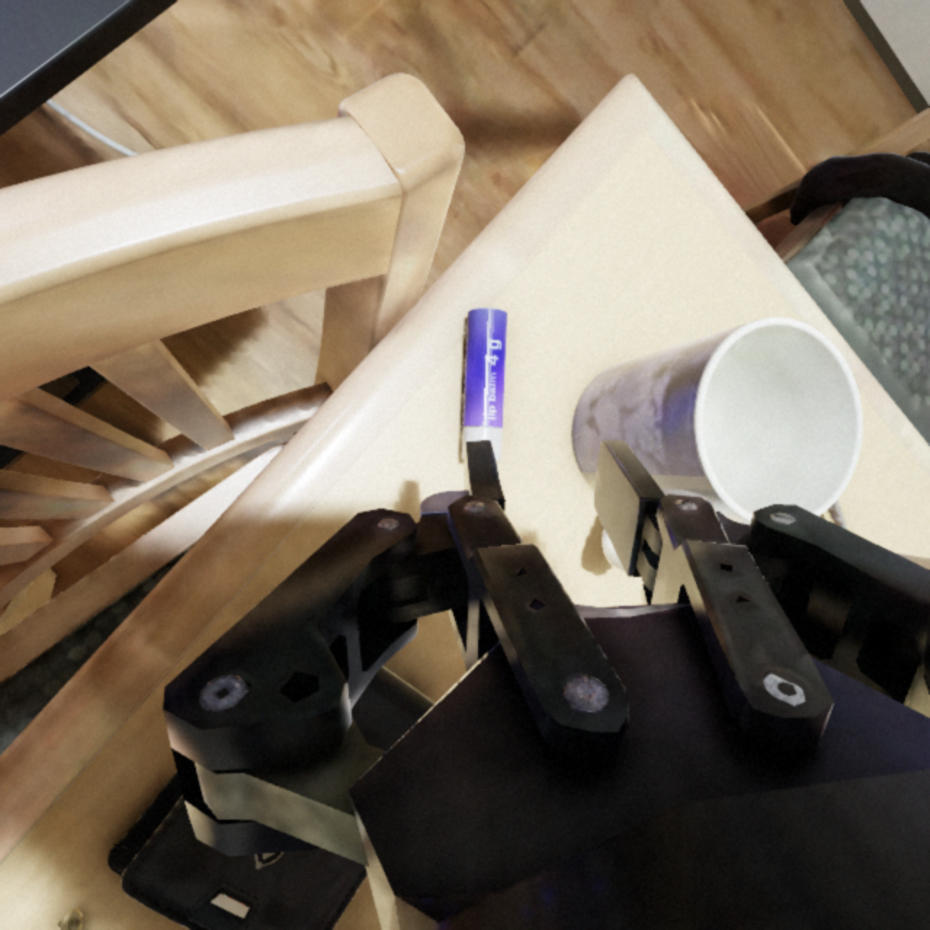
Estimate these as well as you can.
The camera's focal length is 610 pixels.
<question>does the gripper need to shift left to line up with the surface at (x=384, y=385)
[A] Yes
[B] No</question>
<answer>A</answer>
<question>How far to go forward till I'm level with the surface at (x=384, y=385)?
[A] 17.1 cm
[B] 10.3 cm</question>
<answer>B</answer>
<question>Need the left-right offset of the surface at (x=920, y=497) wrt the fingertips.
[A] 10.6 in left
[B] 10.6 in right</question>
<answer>B</answer>
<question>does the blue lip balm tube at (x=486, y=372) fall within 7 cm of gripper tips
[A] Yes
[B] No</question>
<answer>B</answer>
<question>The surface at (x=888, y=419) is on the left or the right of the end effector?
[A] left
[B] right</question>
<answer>B</answer>
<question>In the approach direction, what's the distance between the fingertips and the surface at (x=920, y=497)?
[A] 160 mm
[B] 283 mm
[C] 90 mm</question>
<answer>A</answer>
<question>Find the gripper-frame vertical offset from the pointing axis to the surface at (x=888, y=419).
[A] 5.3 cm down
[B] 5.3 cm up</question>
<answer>A</answer>
